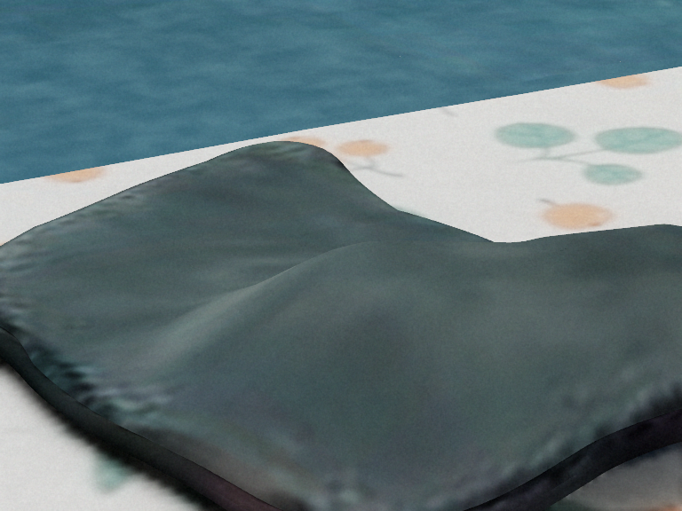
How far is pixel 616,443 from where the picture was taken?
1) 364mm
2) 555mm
2
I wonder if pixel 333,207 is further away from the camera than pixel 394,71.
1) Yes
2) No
2
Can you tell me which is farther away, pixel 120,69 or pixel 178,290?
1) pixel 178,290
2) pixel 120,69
2
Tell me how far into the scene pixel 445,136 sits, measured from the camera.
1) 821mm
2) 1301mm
1
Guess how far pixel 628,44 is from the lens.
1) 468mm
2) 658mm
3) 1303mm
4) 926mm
4
